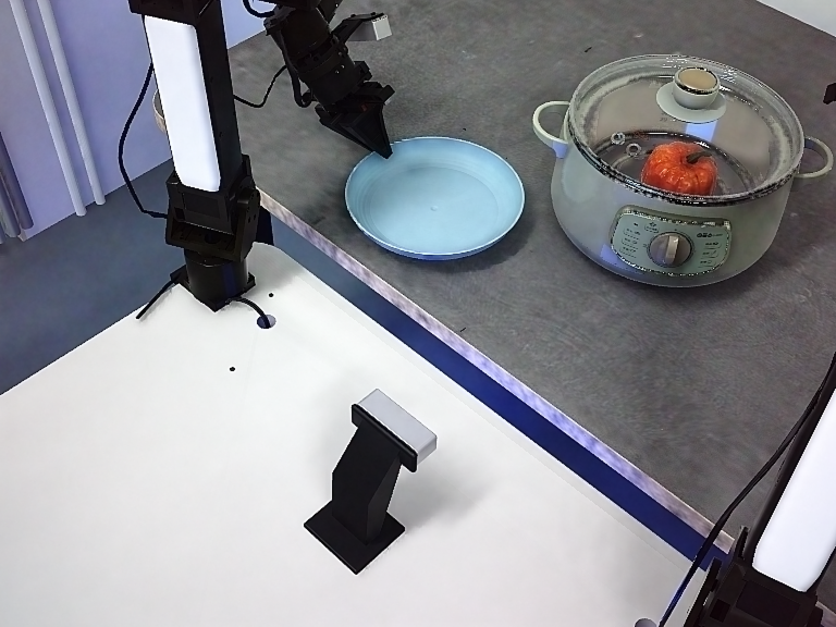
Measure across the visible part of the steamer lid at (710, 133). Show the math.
Real size ≈ 23.5 cm
Opposite edges: (571, 99), (800, 156)
Apparent size = √((800 − 571)² + (156 − 99)²) = 236 px
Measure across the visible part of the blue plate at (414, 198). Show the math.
Real size ≈ 19.8 cm
Opposite edges: (345, 198), (524, 198)
Apparent size = 524 − 345 = 179 px
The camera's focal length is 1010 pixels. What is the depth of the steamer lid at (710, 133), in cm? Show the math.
Depth = focal length × real size ÷ apparent size = 1010 × 23.5 ÷ 236 = 100.6 cm
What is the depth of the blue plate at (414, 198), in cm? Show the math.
Depth = focal length × real size ÷ apparent size = 1010 × 19.8 ÷ 179 = 111.7 cm
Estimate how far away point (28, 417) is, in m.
0.93
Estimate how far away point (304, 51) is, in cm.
105.6
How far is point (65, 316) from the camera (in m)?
2.00
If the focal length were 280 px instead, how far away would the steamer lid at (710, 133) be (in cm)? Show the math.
Depth = focal length × real size ÷ apparent size = 280 × 23.5 ÷ 236 = 27.9 cm
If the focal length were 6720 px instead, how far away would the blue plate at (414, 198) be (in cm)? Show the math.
Depth = focal length × real size ÷ apparent size = 6720 × 19.8 ÷ 179 = 743.3 cm
